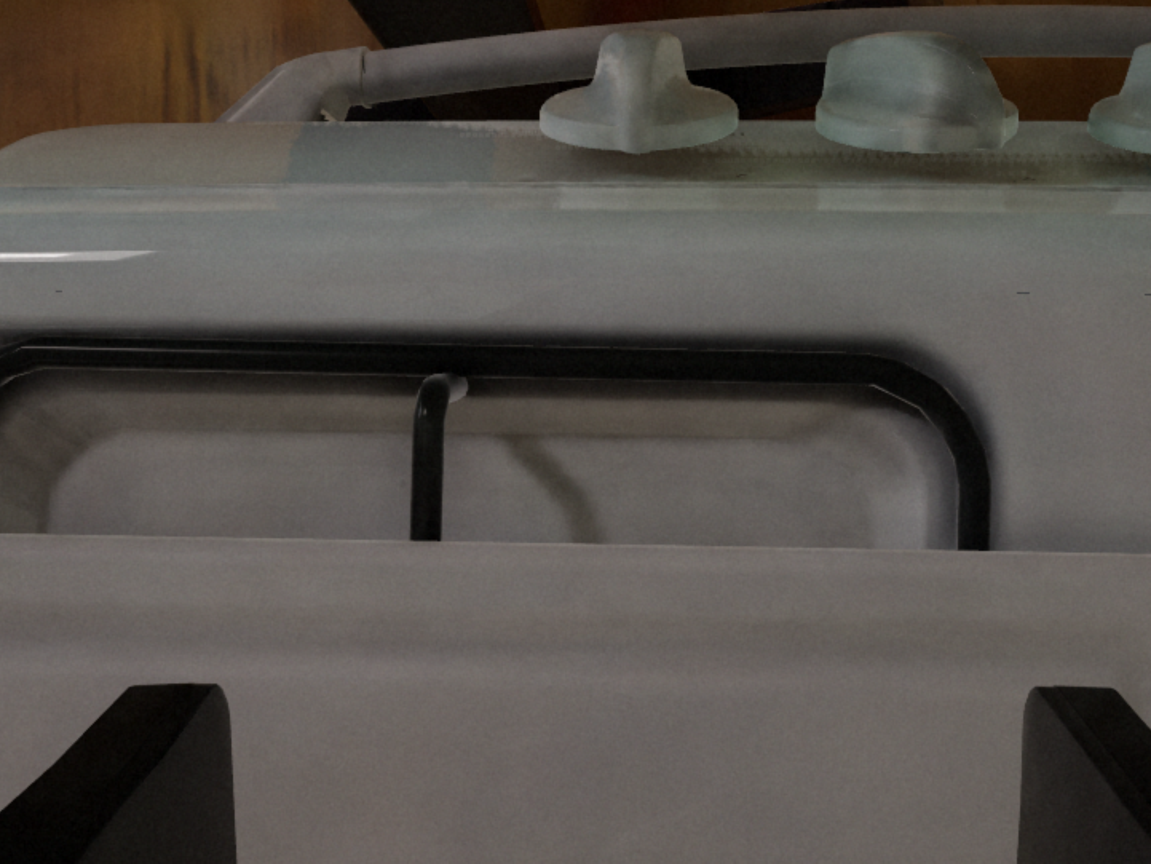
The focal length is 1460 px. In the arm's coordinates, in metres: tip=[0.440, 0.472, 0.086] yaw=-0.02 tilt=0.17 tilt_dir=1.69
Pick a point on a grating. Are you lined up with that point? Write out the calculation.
Grating: at (249, 355)
Spot straight below the gripper: (650, 580)
Offset right in the image ~ -0.086 m
Offset up in the image ~ 0.044 m
Image right, in the arm's axes = (cos(yaw), sin(yaw)) = (cos(-0.02), sin(-0.02)) = (1.000, -0.020)
Image up, in the arm's axes = (-sin(yaw), cos(yaw)) = (0.020, 1.000)
Move = offset right * image right + offset up * image up = -0.086 * (1.000, -0.020) + 0.044 * (0.020, 1.000) = (-0.085, 0.046) m
Goal = tip + move = (0.440, 0.472) + (-0.085, 0.046) = (0.355, 0.518) m
Distance to move = sqrt((-0.085)**2 + 0.046**2) = 0.097 m
Lined up (within 0.02 m)? 0.097 >= 0.02, so no
